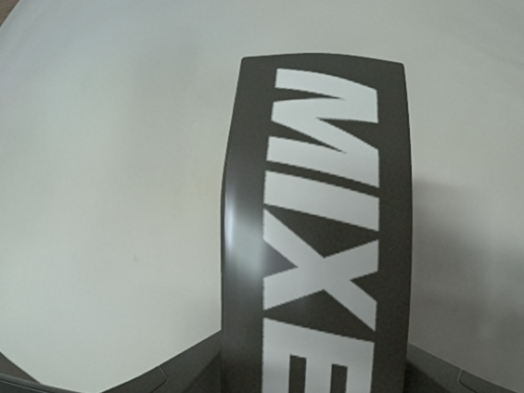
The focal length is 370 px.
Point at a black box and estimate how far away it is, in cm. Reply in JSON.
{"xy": [341, 280], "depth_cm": 7.4}
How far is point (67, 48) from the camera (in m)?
0.225
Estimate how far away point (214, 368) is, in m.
0.079
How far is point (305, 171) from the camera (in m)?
0.075
